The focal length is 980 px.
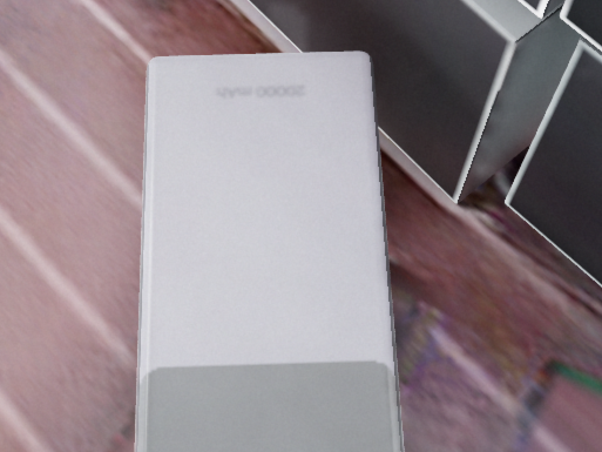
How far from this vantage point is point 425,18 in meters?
0.213

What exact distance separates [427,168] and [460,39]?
2.26 inches

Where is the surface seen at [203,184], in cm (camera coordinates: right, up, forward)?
(-2.0, 0.9, 20.5)

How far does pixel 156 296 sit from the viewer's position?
0.195 m

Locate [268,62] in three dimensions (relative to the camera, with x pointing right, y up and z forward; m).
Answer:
(-0.007, 0.036, 0.218)

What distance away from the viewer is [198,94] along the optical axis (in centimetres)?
21.5

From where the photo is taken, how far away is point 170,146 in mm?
209

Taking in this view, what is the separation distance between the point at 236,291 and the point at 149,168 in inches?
1.33

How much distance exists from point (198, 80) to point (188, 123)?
11 millimetres

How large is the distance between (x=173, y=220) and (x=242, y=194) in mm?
15

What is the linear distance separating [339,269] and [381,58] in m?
0.067

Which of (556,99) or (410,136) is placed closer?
(556,99)

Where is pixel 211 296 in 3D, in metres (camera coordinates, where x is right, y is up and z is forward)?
(-0.018, -0.014, 0.195)

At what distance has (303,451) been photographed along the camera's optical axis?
7.20 inches

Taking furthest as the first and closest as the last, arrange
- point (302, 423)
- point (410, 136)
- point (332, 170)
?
1. point (410, 136)
2. point (332, 170)
3. point (302, 423)

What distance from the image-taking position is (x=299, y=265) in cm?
19.8

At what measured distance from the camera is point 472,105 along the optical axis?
0.221m

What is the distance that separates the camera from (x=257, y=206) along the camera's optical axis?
0.668 ft

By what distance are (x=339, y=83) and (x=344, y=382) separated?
6.7 cm

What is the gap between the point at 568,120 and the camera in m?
0.213

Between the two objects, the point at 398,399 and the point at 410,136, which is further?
the point at 410,136

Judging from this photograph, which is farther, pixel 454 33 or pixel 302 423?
pixel 454 33

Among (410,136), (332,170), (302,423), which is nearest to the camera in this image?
(302,423)
